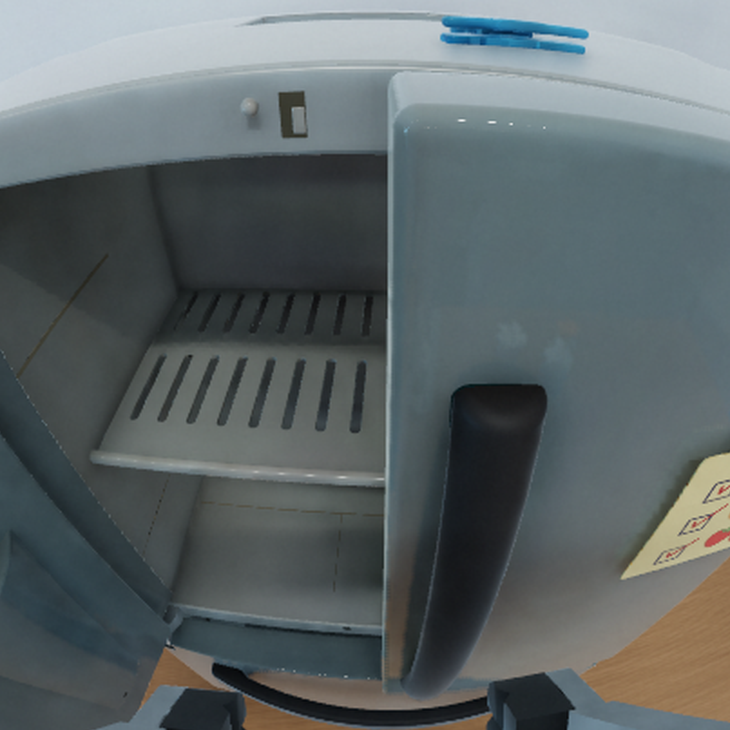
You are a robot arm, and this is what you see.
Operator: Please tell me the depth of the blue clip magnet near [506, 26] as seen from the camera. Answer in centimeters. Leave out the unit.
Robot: 12.6
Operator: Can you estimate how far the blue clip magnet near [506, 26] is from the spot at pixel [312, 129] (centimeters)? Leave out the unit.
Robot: 7.2
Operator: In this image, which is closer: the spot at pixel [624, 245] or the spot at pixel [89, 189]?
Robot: spot at pixel [624, 245]
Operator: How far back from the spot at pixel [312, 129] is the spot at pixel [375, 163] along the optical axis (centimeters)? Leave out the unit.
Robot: 19.1
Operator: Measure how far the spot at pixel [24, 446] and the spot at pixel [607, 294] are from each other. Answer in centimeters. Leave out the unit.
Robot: 24.1
